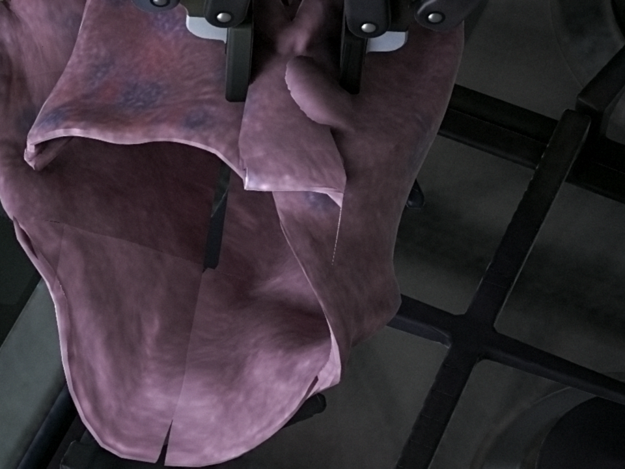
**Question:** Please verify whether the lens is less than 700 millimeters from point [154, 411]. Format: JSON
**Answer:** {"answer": false}

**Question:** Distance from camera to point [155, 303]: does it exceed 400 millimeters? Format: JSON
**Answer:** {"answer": true}

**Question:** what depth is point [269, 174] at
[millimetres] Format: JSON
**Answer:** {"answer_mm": 892}

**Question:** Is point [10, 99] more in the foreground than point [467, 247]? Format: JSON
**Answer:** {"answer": true}

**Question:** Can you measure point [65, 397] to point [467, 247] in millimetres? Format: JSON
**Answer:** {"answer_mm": 191}

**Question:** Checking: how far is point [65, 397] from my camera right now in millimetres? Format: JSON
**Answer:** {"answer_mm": 1067}

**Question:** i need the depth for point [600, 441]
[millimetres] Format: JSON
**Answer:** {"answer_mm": 1108}

